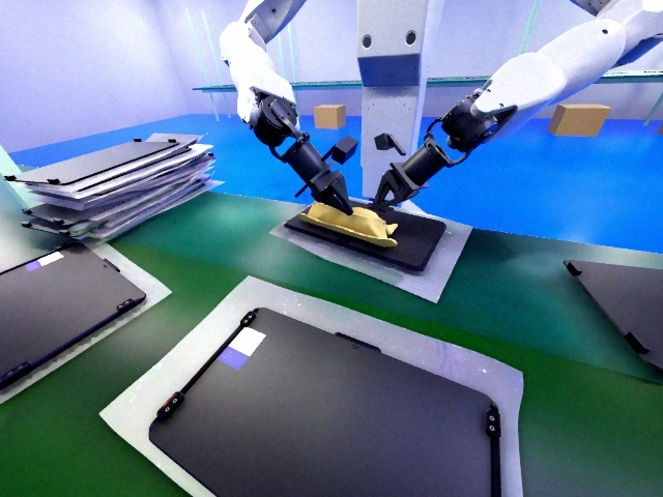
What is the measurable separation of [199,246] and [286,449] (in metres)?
0.46

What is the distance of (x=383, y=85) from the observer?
0.80 m

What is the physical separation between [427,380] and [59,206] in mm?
898

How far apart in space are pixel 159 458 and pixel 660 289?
710 millimetres

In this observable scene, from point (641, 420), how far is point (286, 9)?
1.07 m

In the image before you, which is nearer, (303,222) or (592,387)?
(592,387)

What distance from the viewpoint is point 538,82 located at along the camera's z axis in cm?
39.5

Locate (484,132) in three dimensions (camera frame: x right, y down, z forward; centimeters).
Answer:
(23.5, -17.9, 38.9)

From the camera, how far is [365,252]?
0.51 meters

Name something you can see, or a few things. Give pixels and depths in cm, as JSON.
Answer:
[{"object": "whitish packaging sheet", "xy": [209, 184], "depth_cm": 88.2}, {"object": "yellow cloth", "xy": [353, 224], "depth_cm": 52.9}, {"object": "thin rectangular sheet", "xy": [447, 247], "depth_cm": 52.5}]

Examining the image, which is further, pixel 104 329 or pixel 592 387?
pixel 104 329

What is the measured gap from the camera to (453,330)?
37.1 cm

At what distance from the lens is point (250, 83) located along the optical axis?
0.45 m

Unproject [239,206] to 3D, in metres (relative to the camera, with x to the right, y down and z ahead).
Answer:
(-0.268, -0.123, 0.738)

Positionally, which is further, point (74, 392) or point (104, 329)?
point (104, 329)

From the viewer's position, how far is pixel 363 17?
0.68 meters

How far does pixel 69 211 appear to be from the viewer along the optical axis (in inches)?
23.74

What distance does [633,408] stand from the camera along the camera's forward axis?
28.1 cm
